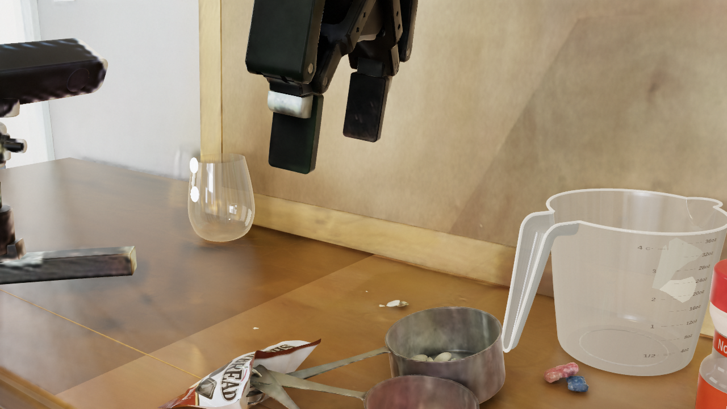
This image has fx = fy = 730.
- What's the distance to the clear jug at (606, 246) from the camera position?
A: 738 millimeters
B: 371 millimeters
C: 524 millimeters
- C
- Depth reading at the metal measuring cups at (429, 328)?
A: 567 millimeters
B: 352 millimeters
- A
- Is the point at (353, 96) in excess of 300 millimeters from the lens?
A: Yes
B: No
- A
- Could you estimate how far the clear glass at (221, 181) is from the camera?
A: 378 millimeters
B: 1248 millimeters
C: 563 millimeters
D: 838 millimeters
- D
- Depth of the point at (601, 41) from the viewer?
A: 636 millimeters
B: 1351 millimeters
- A
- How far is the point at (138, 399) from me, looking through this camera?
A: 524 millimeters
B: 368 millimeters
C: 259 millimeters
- A
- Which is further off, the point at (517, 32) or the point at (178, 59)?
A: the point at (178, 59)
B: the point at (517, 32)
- A
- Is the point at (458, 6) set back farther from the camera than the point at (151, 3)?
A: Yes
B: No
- B
